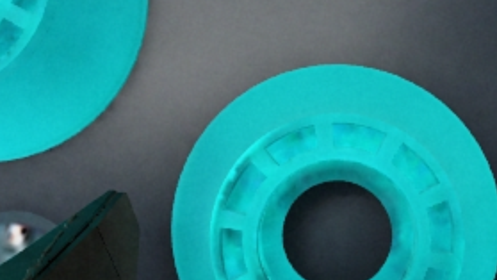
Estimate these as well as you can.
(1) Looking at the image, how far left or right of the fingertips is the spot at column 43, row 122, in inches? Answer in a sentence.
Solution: Seen from the wrist camera, the spot at column 43, row 122 is offset from the fingertips by 2.0 in left.
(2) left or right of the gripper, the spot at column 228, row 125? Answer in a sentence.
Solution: Relative to the gripper, the spot at column 228, row 125 is on the left.
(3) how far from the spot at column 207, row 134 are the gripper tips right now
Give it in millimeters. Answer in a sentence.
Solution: The Euclidean distance from the gripper fingertips to the spot at column 207, row 134 is 39 mm.
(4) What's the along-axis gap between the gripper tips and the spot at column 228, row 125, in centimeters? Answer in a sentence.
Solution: Measured along the approach axis, the fingertips are short of the spot at column 228, row 125 by 2.5 cm.
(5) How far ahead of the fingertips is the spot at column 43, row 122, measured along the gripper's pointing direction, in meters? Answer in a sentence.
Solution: The forward distance from the fingertips along the tool axis to the spot at column 43, row 122 is 0.025 m.
